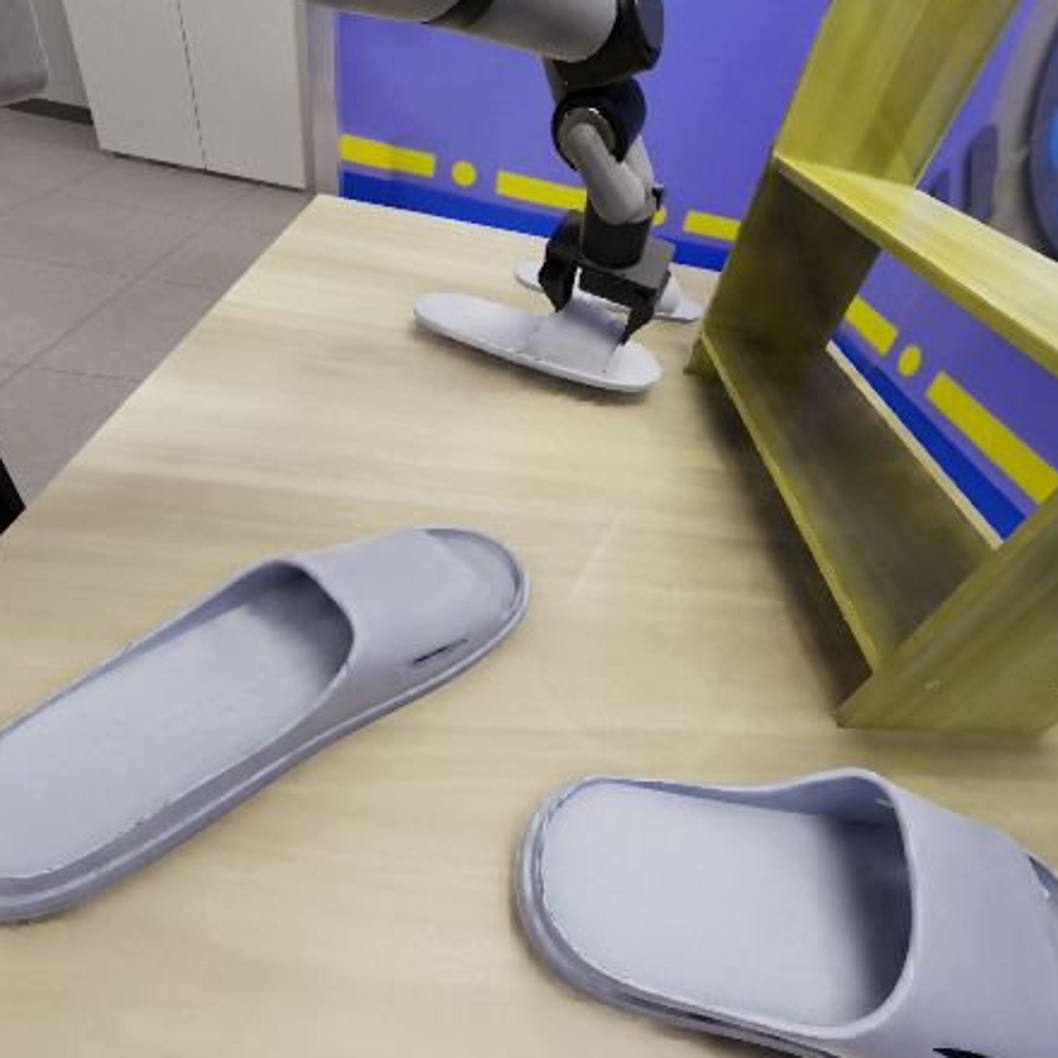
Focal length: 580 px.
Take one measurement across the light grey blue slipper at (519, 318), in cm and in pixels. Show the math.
Physical size ≈ 24.3 cm
Opposite edges: (442, 293), (660, 366)
Apparent size = √((660 − 442)² + (366 − 293)²) = 230 px
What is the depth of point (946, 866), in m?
0.245
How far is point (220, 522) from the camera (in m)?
0.375
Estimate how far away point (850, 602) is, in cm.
35.8
